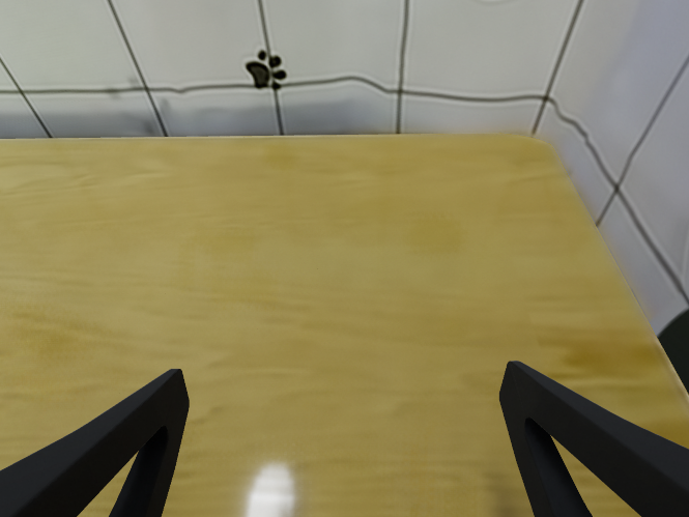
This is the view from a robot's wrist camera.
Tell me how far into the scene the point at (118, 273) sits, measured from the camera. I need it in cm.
27.3
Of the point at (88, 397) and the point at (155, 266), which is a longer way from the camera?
point at (155, 266)
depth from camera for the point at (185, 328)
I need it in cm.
24.3
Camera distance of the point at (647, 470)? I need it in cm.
6.2
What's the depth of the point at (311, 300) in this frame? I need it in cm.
25.6
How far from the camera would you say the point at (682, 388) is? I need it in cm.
21.7
